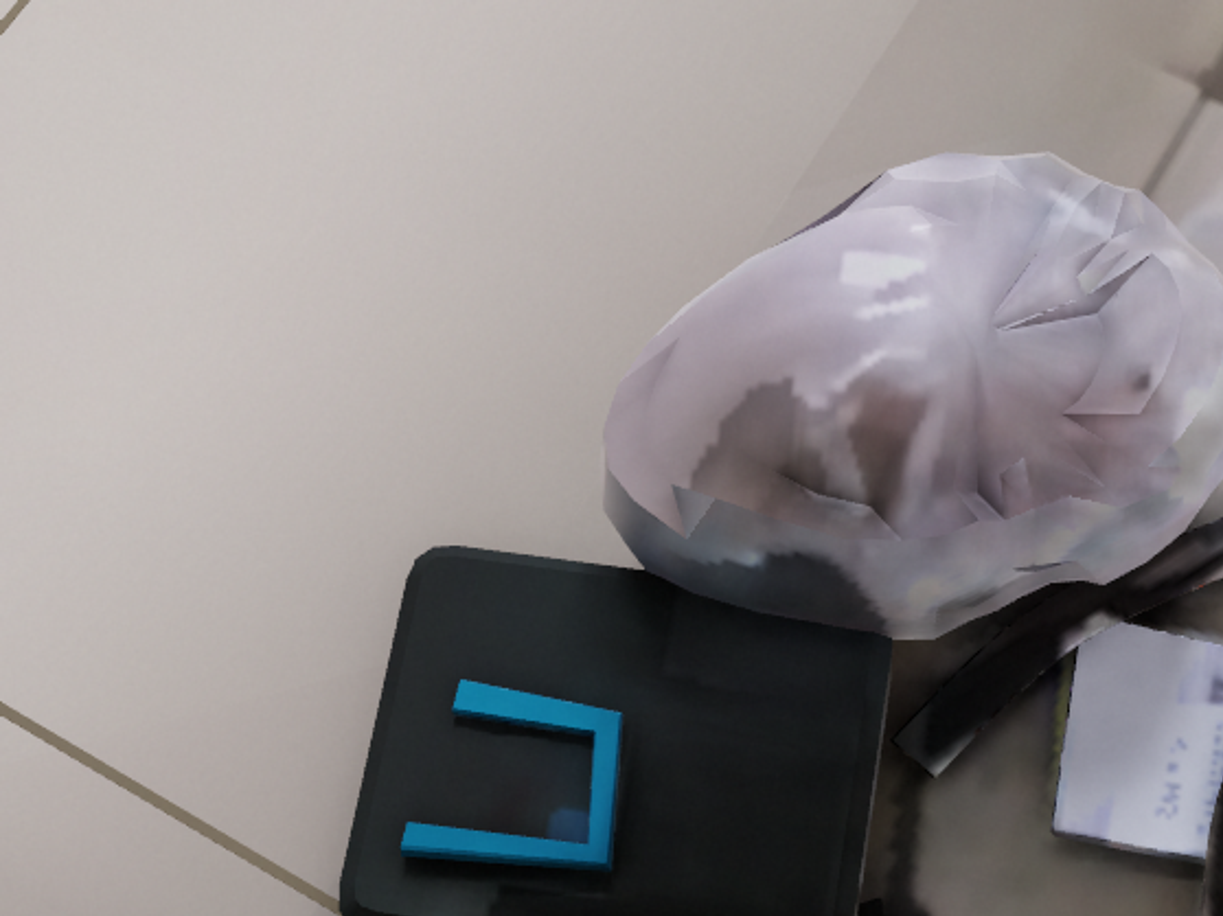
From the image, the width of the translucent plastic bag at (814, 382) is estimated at 131 mm.
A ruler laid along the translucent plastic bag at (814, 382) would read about 188 mm.
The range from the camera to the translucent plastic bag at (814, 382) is 763 mm.
